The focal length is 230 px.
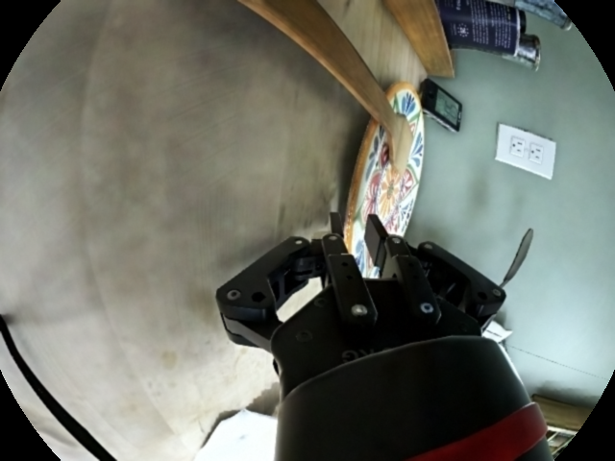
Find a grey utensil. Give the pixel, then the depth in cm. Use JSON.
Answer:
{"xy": [515, 268], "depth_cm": 24.7}

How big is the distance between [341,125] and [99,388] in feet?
0.720

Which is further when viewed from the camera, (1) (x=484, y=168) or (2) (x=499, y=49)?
(1) (x=484, y=168)

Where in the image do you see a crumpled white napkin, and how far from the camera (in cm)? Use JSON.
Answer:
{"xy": [235, 435], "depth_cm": 16.0}

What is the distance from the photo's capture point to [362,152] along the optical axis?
0.159 metres

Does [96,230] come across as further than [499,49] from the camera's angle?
No

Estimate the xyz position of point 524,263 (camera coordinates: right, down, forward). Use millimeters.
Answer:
(385, 59, 283)

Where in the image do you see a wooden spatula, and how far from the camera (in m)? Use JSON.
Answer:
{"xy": [325, 32], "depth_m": 0.077}

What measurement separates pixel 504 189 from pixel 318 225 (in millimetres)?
354

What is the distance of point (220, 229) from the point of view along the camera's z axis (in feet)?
0.341

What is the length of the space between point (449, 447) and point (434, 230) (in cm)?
42.2

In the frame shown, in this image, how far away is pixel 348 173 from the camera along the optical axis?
7.31 inches

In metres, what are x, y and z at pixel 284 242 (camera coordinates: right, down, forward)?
(-0.012, 0.006, 0.119)

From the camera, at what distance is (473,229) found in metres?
0.339

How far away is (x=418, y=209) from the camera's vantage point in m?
0.396

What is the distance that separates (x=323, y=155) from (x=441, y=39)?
242 mm

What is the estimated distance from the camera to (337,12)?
0.358 feet

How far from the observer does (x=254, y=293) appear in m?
0.085

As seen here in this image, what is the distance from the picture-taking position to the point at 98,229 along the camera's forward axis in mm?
58

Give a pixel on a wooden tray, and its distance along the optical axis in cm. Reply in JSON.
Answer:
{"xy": [427, 46], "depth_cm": 21.4}

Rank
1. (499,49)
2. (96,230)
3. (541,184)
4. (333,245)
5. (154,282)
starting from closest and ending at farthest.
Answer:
(96,230) → (154,282) → (333,245) → (499,49) → (541,184)
